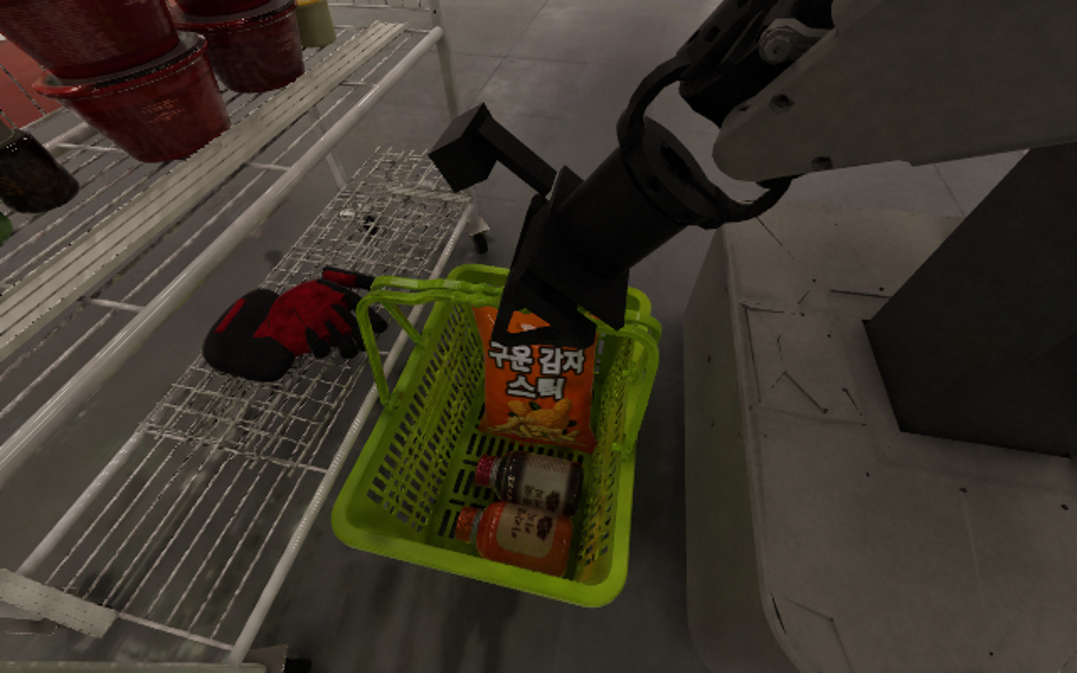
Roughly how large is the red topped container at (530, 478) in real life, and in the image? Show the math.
Real size ≈ 11.1 cm
Edges: (491, 472), (582, 491)
Apparent size = √((582 − 491)² + (491 − 472)²) = 93 px
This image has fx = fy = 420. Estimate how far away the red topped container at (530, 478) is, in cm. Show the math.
Distance = focal length × real size / apparent size = 420 × 11.1 / 93 = 50.1 cm
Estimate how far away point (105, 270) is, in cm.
27.0
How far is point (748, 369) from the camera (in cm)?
38.4
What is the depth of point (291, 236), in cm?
89.0
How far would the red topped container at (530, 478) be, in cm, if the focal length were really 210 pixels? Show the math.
Distance = focal length × real size / apparent size = 210 × 11.1 / 93 = 25.1 cm
